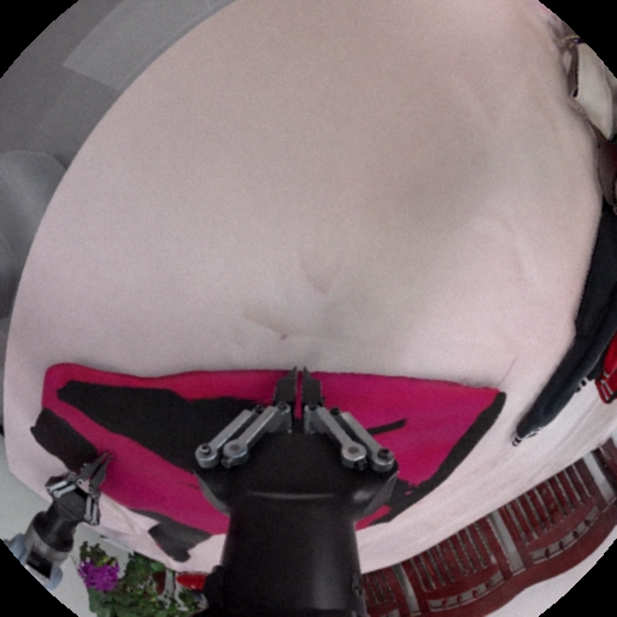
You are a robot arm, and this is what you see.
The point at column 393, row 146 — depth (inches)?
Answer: It's roughly 5.7 inches from the lens.
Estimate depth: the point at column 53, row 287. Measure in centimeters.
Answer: About 16.2 centimeters.
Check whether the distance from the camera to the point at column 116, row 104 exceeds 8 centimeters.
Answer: yes
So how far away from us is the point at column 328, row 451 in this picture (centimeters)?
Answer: Its depth is about 11.0 centimeters.
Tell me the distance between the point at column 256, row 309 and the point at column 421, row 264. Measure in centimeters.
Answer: I'd say 12.6 centimeters.
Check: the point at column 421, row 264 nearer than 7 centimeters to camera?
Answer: no
